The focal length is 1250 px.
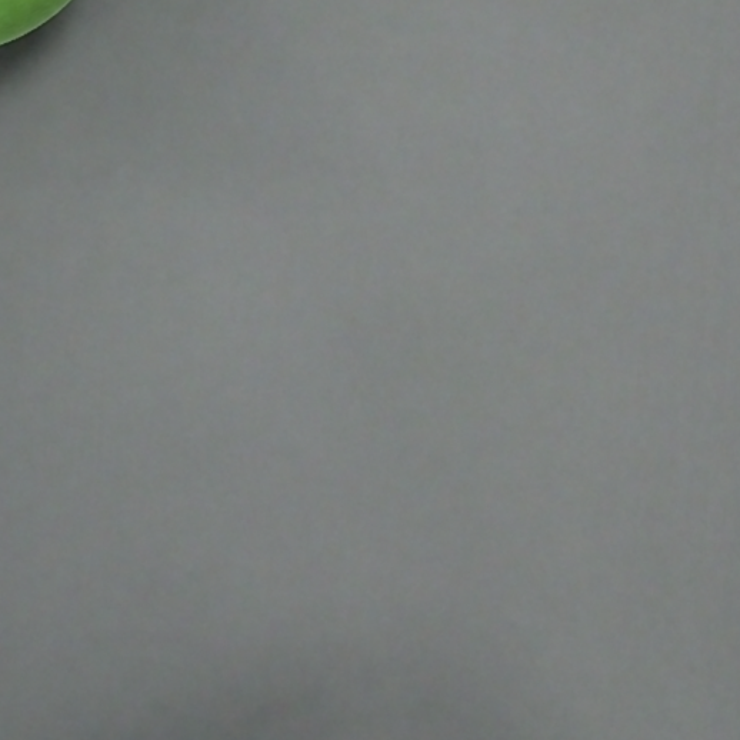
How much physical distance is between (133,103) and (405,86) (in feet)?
0.213

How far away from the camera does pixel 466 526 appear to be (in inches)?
11.37

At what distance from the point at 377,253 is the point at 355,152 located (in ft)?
0.080

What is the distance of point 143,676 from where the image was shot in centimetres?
26.2

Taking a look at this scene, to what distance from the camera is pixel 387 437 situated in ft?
0.934

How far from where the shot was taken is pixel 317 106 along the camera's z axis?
0.288 metres

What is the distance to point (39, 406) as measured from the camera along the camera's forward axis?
26.1 centimetres

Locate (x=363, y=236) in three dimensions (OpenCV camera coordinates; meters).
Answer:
(-0.001, -0.031, 0.288)

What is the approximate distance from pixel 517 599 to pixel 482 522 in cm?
2.0

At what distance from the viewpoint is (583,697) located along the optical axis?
294 mm

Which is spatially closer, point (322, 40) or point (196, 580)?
point (196, 580)

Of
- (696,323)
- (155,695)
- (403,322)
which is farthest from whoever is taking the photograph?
(696,323)

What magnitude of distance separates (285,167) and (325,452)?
0.214ft

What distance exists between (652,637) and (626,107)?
5.22 inches

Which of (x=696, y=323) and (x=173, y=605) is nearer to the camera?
(x=173, y=605)

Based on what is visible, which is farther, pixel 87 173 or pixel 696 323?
pixel 696 323

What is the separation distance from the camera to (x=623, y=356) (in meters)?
0.307

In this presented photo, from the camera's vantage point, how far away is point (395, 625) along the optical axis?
0.921 ft

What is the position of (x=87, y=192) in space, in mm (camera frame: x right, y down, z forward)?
(-61, -38, 268)

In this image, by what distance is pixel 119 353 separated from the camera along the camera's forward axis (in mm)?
267

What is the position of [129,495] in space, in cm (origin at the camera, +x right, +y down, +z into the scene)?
(-5.1, 2.6, 26.5)

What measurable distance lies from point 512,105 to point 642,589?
0.122 metres

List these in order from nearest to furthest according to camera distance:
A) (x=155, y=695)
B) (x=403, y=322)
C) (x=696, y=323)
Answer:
(x=155, y=695) → (x=403, y=322) → (x=696, y=323)
